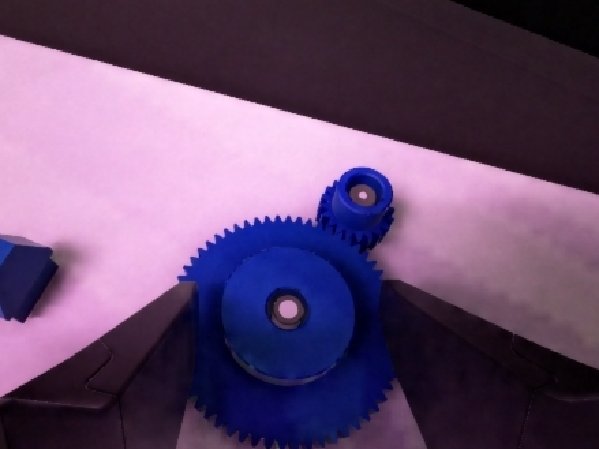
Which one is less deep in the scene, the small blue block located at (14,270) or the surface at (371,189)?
The small blue block located at (14,270), it seems.
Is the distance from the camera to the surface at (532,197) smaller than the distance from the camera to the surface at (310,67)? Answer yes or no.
Yes.
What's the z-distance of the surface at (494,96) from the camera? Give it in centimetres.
Roughly 18.7cm.
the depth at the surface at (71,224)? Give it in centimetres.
13.6cm or so.
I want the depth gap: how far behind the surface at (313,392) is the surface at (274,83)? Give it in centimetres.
The gap is 6.6cm.
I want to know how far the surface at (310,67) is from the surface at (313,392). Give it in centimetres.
Estimated: 12.7cm.
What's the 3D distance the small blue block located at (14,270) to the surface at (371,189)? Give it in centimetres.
Around 9.7cm.
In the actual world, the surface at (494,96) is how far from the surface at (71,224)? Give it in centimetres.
Just about 16.5cm.
